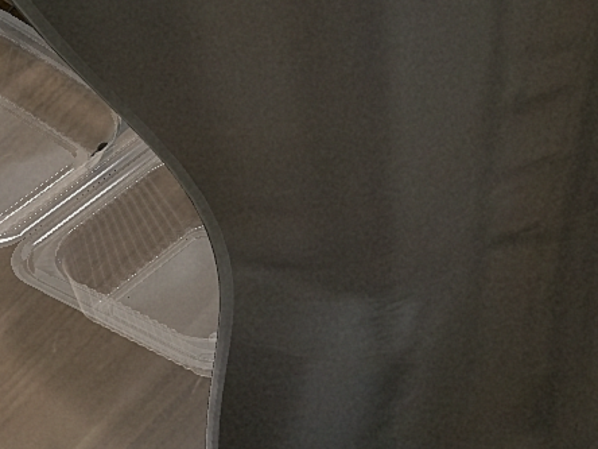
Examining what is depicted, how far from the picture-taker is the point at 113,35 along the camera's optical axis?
0.471m

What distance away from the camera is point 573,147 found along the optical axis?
0.594m

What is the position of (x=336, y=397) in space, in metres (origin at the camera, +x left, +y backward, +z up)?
(-0.009, -0.662, -0.044)

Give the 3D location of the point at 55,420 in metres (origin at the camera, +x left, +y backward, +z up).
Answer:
(0.112, -1.200, -0.090)

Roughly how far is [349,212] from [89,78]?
8.9cm

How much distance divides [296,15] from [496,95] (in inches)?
3.42

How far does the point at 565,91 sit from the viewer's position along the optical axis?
1.876 feet

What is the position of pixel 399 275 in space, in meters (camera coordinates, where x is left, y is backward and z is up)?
(-0.023, -0.600, -0.012)

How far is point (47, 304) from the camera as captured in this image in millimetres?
1253

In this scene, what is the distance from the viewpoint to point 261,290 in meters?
0.604

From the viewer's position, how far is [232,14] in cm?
46.8

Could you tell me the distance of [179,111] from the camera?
1.640ft

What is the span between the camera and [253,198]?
545mm

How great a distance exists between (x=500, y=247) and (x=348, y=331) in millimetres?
42

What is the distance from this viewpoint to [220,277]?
597 mm
